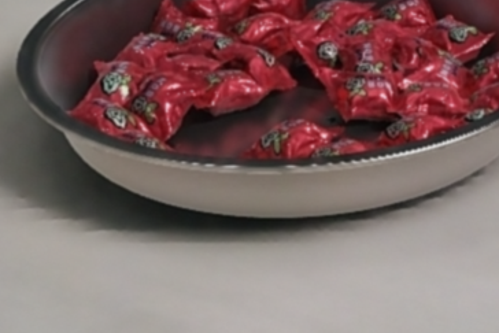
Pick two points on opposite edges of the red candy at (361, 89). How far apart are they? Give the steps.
True size ≈ 2.0 cm
Edge pixels: (361, 119), (362, 72)
Apparent size = sqrt((362 - 361)^2 + (119 - 72)^2) = 47 px
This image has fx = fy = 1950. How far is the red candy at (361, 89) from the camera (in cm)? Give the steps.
Distance from the camera = focal length * true size / apparent size = 1950 * 2.0 / 47 = 83.0 cm
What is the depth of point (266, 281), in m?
0.715
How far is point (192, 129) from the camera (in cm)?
82.5
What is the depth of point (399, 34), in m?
0.873
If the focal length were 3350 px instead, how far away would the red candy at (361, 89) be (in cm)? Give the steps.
Distance from the camera = focal length * true size / apparent size = 3350 * 2.0 / 47 = 142.6 cm
